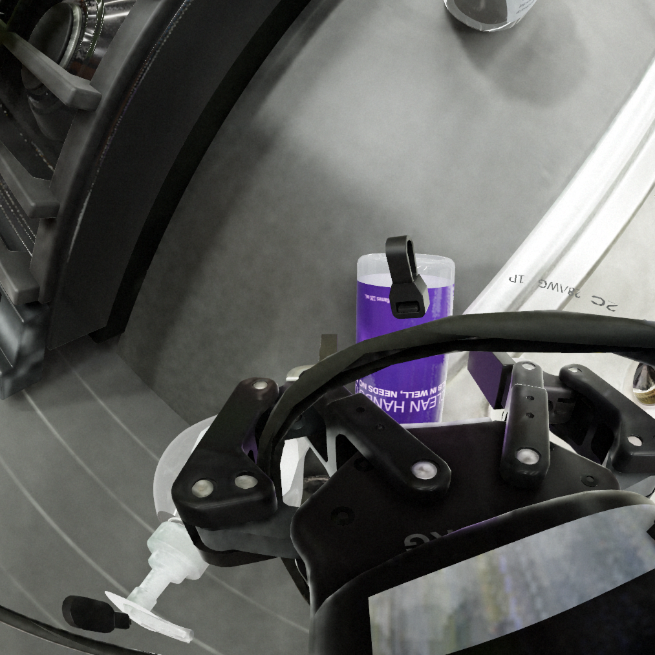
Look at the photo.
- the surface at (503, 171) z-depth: 6 in
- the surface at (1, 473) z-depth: 6 in
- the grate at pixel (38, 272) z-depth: 6 in
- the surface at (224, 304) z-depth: 9 in
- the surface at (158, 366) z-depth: 11 in
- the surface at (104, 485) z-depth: 8 in
